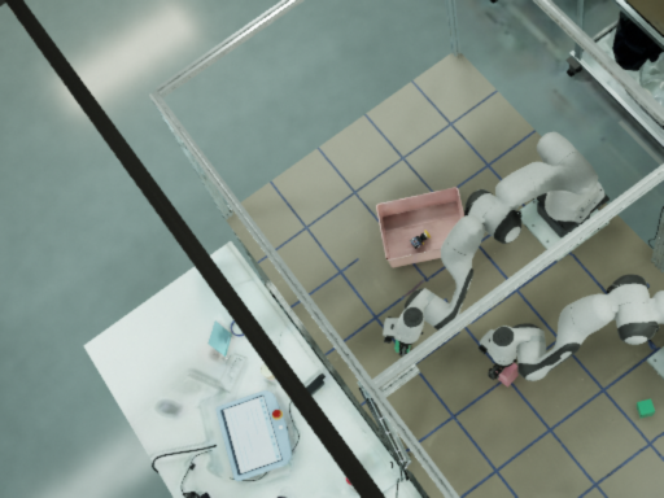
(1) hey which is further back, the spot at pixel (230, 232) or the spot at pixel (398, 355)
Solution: spot at pixel (230, 232)
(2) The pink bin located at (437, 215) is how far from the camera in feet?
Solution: 14.0
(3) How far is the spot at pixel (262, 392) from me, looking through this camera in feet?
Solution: 13.6
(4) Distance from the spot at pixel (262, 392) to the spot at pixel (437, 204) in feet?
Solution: 3.2
